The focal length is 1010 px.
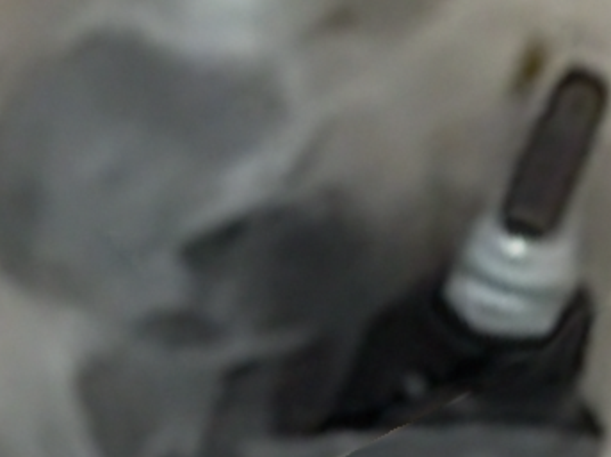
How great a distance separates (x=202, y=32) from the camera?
0.442 feet

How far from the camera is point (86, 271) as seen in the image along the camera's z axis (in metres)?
0.149

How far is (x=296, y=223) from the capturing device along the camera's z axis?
0.485 feet

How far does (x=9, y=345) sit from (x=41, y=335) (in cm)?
1.0

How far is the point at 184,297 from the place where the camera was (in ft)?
0.486

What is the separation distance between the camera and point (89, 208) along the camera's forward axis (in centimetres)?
14.5

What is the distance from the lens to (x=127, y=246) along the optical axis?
142mm

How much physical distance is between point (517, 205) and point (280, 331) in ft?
0.135

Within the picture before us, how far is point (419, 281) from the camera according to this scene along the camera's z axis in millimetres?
152

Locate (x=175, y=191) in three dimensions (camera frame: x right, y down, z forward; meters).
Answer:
(-0.018, -0.005, 0.139)

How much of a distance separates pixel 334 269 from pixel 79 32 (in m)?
0.048

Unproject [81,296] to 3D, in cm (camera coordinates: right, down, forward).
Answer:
(-3.3, 1.0, 15.0)

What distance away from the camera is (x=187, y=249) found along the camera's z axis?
5.73 inches

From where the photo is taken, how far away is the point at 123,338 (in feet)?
0.487

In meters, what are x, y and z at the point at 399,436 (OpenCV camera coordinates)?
(0.016, 0.035, 0.170)
